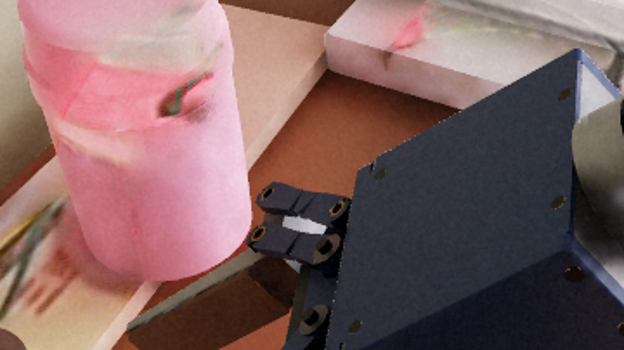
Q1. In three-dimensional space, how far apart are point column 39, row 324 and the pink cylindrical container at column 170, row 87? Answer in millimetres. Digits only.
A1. 120

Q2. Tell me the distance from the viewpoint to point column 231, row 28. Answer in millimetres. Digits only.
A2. 921

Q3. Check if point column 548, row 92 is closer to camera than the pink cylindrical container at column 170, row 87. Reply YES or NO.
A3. YES

